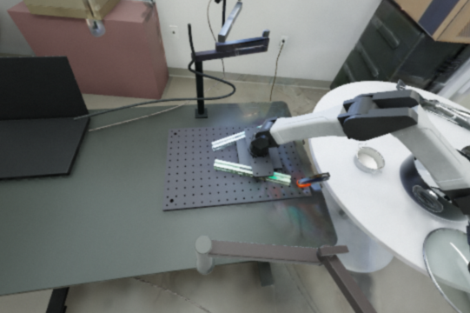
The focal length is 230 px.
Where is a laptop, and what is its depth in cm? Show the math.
Pixel: (16, 149)
Opposite edges: (21, 56), (23, 178)
Size in the image = √((23 − 21)² + (178 − 56)²) = 122 px
Actual size ≈ 38.3 cm
Depth = focal length × actual size / size in the image = 230 × 38.3 / 122 = 72.2 cm
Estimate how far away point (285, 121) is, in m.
0.626
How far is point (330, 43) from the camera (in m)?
1.925
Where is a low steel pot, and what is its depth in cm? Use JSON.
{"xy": [361, 160], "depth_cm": 85.2}
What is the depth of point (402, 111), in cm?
41.1
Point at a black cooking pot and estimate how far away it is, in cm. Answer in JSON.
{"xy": [448, 212], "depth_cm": 67.2}
